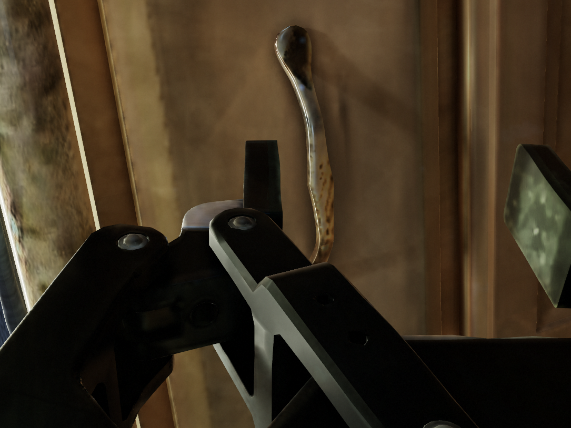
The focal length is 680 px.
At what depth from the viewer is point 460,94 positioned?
340 millimetres

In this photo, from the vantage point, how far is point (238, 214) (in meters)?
0.122

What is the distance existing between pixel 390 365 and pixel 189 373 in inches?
9.69

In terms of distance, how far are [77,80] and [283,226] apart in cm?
10.8

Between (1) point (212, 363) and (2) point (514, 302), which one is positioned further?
(2) point (514, 302)

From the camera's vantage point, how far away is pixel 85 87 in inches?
10.77

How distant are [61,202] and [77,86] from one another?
0.056 metres

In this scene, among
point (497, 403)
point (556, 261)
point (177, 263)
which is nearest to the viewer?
point (497, 403)

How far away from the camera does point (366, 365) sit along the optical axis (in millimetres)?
83

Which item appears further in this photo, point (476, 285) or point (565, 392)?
point (476, 285)

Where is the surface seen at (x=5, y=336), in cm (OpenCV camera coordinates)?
(-16.3, 7.2, 40.0)

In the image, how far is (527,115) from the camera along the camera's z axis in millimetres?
340

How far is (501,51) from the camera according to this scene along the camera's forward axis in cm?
32.2

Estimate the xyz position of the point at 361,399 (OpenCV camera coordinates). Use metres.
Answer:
(0.009, 0.021, 0.078)

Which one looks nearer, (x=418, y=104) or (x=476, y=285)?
(x=418, y=104)

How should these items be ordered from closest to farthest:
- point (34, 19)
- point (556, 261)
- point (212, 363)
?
point (556, 261), point (34, 19), point (212, 363)

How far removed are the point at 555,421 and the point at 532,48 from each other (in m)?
0.280

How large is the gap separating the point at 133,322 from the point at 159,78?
0.167 m

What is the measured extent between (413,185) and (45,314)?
256 mm

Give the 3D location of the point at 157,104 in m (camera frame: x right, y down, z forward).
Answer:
(-0.051, -0.043, 0.269)

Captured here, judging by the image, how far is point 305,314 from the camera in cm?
9.1

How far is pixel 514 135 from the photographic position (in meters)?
0.340

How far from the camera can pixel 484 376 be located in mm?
91
